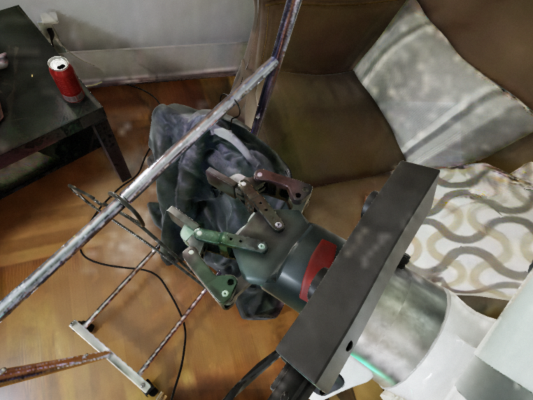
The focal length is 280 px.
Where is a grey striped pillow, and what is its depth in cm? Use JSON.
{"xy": [449, 111], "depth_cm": 90.3}
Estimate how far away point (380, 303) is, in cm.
18.4
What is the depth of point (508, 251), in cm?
70.5
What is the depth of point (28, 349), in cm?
102.9
